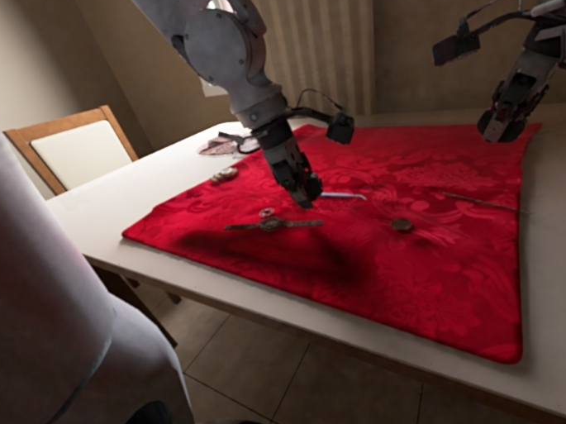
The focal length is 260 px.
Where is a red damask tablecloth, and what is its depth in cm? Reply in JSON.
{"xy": [459, 283], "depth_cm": 33.0}
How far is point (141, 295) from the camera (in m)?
1.548
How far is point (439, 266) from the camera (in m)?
0.357
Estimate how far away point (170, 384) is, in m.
0.216
